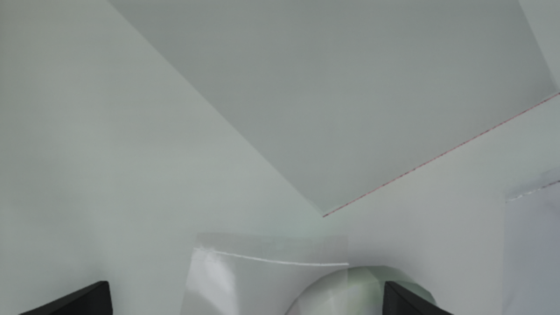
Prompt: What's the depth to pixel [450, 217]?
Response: Relative to the camera, pixel [450, 217] sits at a depth of 19 cm.

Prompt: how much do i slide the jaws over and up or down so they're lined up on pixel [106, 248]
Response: To center pixel [106, 248] on the tool axis, the gripper moves 5 cm left and 2 cm up.

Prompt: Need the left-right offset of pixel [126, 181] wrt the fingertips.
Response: The arm's lateral step to align the jaws with pixel [126, 181] is 4 cm left.

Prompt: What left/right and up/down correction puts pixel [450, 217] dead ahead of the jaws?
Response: To aim the arm at pixel [450, 217], jog it 8 cm right and 1 cm up.

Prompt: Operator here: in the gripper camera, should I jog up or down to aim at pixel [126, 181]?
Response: In the camera picture, the jaws need to travel toward pixel [126, 181] by going up.

